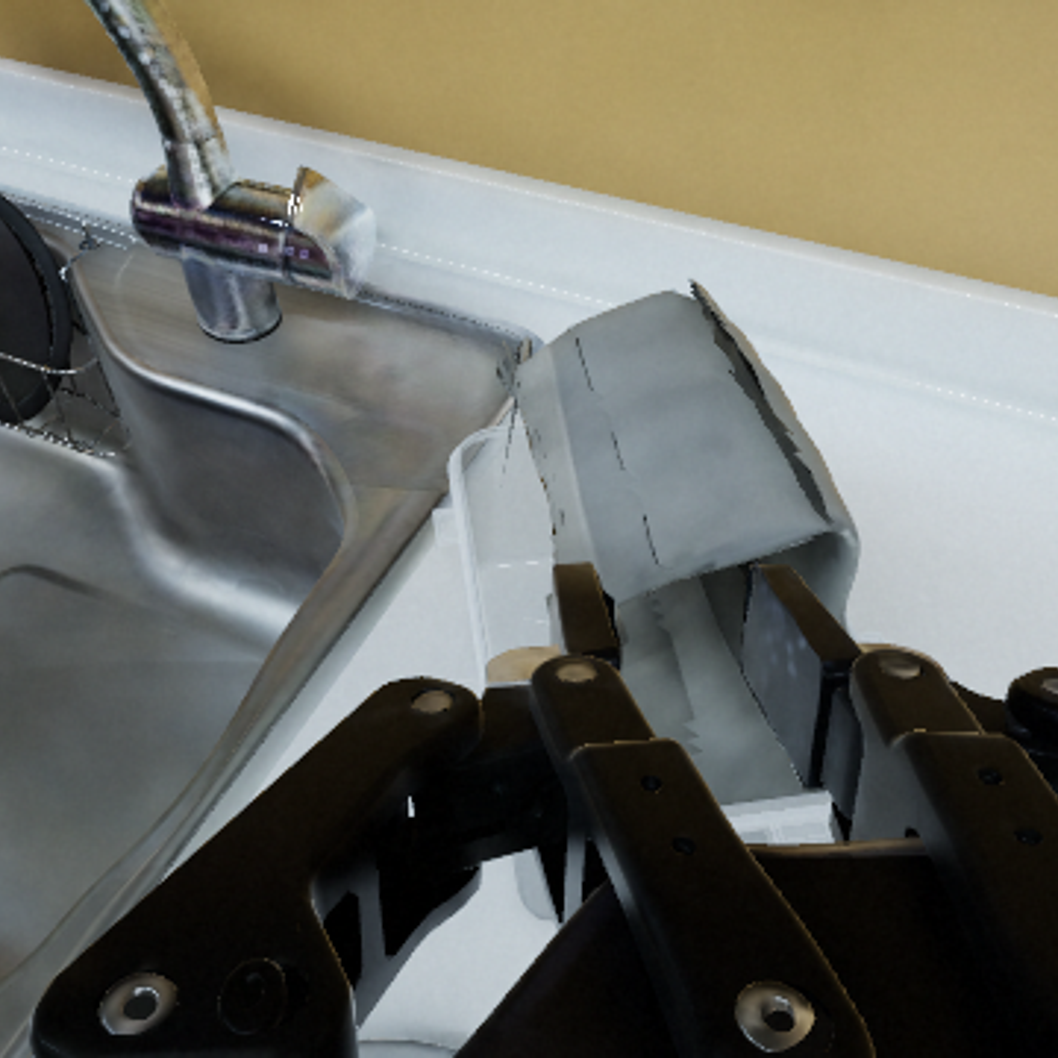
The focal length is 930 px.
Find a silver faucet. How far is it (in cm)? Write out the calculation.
Location: (204, 180)
Edge pixels: (168, 141), (281, 311)
Span in pixels = √((281 − 168)² + (311 − 141)²) = 204 px
Real span ≈ 11.6 cm
Distance from the camera = focal length × real span / span in pixels = 930 × 11.6 / 204 = 52.9 cm
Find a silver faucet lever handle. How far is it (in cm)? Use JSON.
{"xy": [318, 204], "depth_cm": 42.9}
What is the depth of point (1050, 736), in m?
0.112
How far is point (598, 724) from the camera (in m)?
0.106
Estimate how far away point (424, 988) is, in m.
0.299
